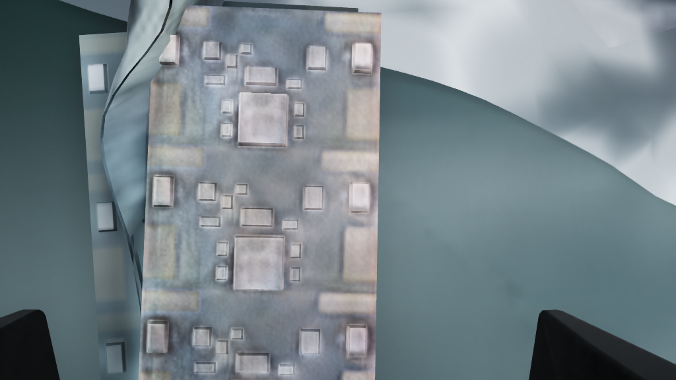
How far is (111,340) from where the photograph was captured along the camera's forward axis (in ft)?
0.339

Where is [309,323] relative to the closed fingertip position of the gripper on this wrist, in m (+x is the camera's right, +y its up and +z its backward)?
(0.002, 0.001, -0.011)

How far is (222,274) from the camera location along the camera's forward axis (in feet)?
0.331

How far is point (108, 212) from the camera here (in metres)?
0.103

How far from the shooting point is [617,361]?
6.5 cm

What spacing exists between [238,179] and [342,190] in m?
0.016

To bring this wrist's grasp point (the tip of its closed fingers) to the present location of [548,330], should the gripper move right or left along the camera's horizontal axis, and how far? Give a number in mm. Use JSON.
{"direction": "right", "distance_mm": 33}

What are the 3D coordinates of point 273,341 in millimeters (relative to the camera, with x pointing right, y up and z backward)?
(-10, -23, -101)

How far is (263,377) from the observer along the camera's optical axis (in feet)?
0.330

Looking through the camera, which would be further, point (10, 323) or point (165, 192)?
point (165, 192)

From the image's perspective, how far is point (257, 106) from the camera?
10.1cm

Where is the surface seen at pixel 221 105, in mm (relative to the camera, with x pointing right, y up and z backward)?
(-18, 13, -103)

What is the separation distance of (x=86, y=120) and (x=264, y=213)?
0.033m

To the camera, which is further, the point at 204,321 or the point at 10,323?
the point at 204,321

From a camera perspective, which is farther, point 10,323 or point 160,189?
point 160,189

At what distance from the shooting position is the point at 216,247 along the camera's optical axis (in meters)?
0.101

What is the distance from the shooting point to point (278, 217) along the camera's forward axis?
102 mm

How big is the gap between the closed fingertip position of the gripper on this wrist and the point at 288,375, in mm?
12

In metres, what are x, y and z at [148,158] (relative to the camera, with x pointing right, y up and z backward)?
(-0.029, 0.005, -0.102)

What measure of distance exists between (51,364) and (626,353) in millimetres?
73

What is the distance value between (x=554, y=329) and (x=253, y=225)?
0.152 feet

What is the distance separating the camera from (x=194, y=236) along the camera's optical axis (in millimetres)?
101

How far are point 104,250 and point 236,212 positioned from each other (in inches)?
0.87

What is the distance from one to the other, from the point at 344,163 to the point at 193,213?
2.5 centimetres
